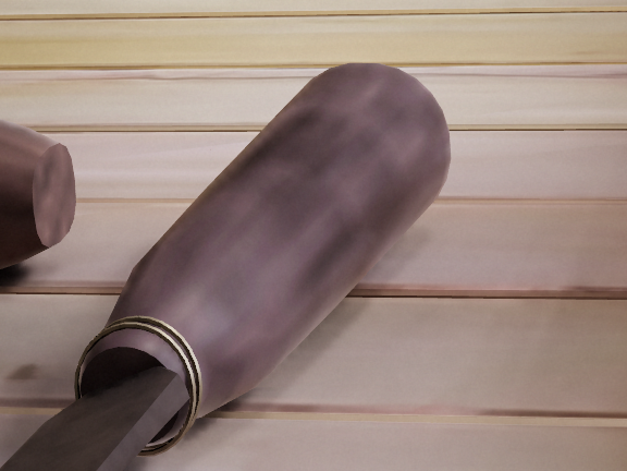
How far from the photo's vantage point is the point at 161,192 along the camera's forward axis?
77.5 cm

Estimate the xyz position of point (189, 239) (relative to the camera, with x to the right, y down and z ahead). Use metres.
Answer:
(-0.027, 0.001, 0.596)

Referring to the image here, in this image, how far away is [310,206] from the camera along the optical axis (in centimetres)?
62.6

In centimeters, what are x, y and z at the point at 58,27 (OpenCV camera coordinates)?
(-9.2, -7.5, 99.7)

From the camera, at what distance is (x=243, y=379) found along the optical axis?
1.920 ft

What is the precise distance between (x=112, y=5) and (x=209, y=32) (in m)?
0.068

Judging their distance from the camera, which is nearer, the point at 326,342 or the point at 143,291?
the point at 143,291

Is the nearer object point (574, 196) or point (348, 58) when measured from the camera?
point (574, 196)

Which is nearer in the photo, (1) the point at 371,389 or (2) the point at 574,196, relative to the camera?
(1) the point at 371,389

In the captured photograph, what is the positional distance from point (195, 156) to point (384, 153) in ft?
0.493

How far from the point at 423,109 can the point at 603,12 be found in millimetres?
275

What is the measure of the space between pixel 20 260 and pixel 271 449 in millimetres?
141

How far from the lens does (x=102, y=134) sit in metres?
0.843

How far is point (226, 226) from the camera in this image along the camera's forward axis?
0.603 meters

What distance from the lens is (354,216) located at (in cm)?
64.1

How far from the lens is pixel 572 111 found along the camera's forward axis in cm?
83.2

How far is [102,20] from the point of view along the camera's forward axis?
1.005 meters

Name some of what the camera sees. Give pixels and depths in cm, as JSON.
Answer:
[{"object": "chisel", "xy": [201, 274], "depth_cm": 58.3}]
